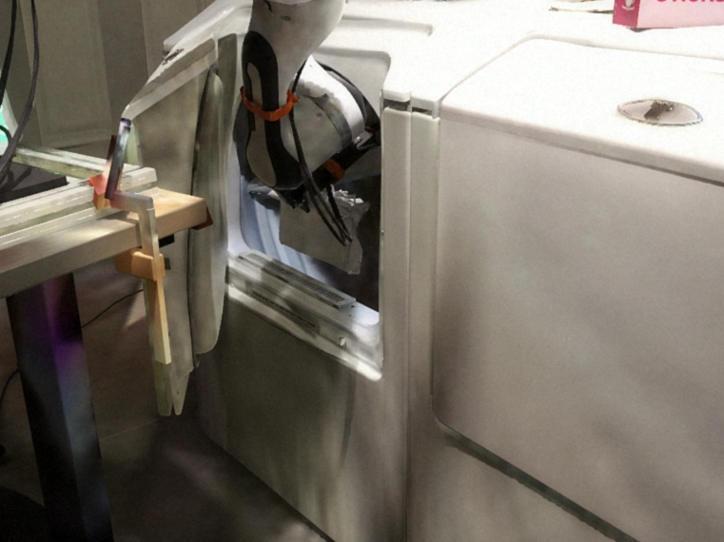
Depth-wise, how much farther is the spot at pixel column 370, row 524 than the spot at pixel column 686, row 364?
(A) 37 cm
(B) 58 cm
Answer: (B) 58 cm
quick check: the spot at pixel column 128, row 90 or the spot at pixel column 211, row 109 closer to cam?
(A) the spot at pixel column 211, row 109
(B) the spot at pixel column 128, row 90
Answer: (A) the spot at pixel column 211, row 109
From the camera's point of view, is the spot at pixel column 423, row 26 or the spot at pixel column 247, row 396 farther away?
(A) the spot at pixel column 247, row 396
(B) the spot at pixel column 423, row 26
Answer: (A) the spot at pixel column 247, row 396
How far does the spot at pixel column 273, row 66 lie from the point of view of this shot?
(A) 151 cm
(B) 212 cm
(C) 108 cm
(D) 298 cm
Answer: (C) 108 cm
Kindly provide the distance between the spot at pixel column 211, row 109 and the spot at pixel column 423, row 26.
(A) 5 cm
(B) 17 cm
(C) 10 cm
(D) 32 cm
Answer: (D) 32 cm
